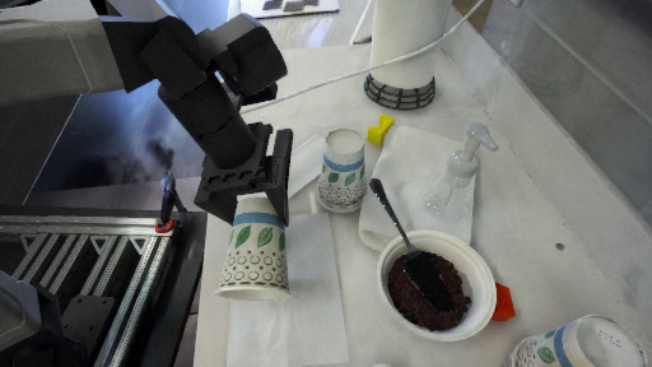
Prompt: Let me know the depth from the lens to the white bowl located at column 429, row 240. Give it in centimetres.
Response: 51.5 centimetres.

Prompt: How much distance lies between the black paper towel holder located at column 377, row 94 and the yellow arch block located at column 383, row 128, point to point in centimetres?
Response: 12.5 centimetres.

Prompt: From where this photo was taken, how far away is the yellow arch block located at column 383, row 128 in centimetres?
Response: 70.3 centimetres.

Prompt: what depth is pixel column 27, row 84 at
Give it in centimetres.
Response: 25.0 centimetres.

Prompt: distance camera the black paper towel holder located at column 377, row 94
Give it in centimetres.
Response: 79.2 centimetres.

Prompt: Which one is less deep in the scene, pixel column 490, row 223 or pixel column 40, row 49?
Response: Pixel column 40, row 49.

